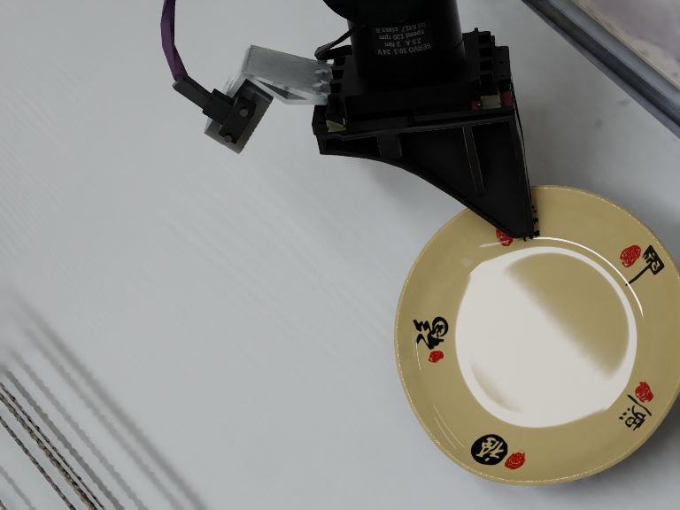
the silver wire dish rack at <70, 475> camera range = 105.6 centimeters
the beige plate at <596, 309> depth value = 105.6 centimeters
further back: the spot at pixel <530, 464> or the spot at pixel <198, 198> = the spot at pixel <198, 198>
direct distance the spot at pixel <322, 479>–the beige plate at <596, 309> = 19.1 centimeters
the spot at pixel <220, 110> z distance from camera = 102.9 centimeters
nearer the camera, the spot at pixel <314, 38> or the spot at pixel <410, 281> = the spot at pixel <410, 281>
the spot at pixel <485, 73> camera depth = 100.6 centimeters
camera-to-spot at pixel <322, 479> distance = 113.7 centimeters
